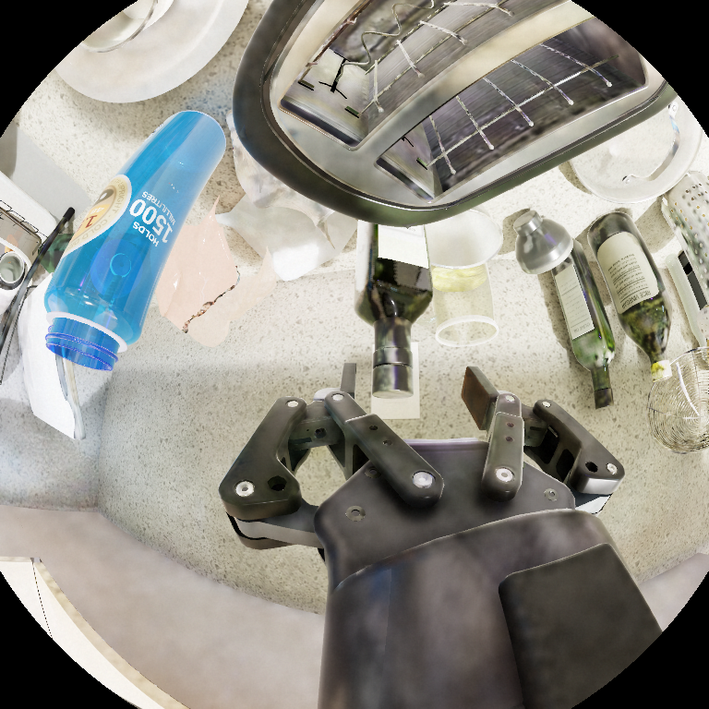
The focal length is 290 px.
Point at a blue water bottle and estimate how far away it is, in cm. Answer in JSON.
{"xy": [127, 216], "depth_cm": 14.5}
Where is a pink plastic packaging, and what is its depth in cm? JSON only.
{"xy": [187, 276], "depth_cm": 35.9}
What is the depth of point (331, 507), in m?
0.070
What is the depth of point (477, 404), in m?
0.140
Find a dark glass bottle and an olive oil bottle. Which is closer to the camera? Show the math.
Dark glass bottle: at (636, 313), depth ≈ 24.2 cm
Olive oil bottle: at (379, 301), depth ≈ 20.4 cm
Depths: 20.4 < 24.2
Answer: olive oil bottle
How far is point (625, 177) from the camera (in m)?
0.181
